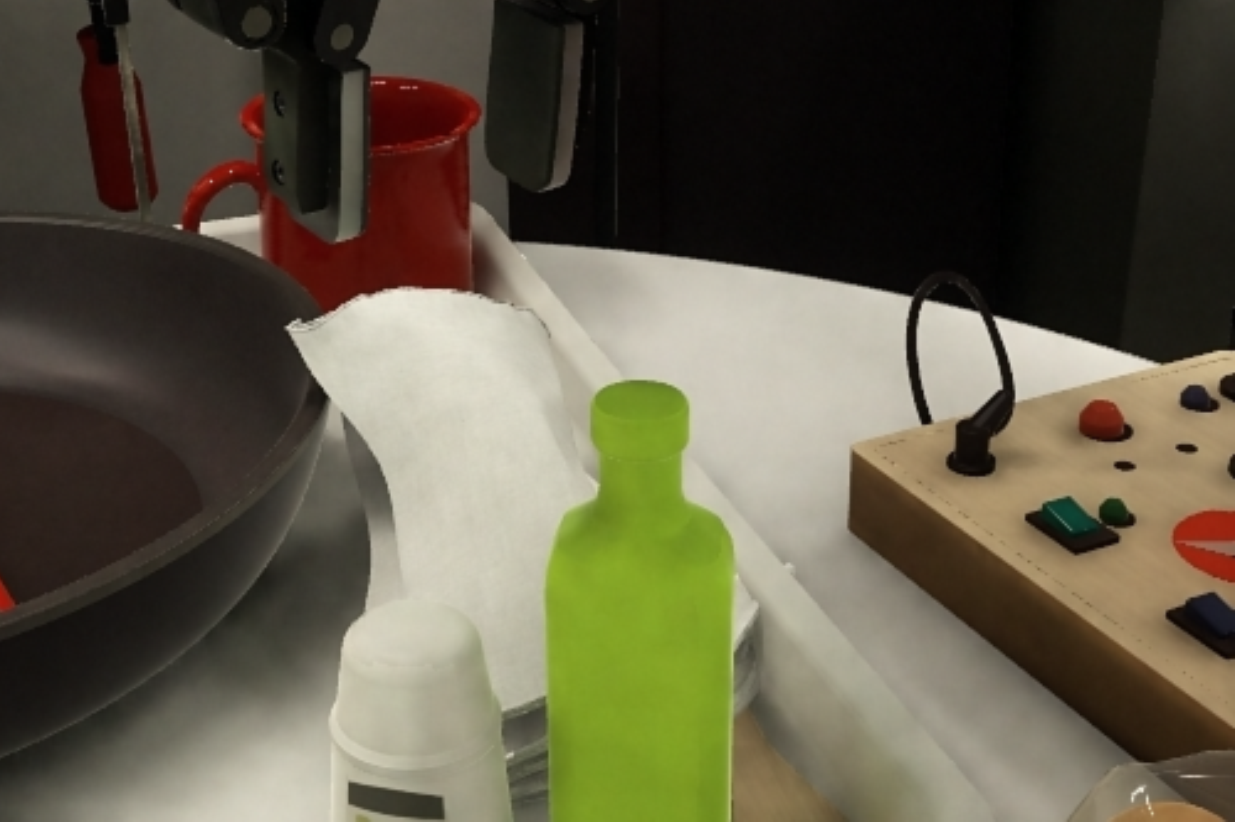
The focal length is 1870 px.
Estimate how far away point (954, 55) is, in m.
1.660
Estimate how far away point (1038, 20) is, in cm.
172.5
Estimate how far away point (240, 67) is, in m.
2.127
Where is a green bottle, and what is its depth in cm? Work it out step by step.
Location: (631, 689)
Edge pixels: (543, 601), (733, 601)
Apparent size = 733 − 543 = 190 px
Actual size ≈ 3.9 cm
Distance from the camera = focal length × actual size / apparent size = 1870 × 3.9 / 190 = 38.4 cm
